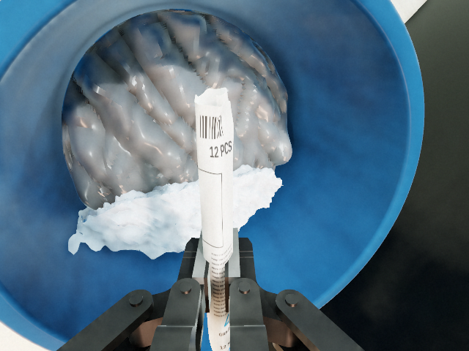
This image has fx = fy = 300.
- how far till the fingertips are even with the crumpled white paper at column 141, row 221
Measure in inches.
= 4.4
- Lateral offset, tool tip to the crumpled white paper at column 141, row 221? Measure in inches. Use signs: + is right.
= -3.2
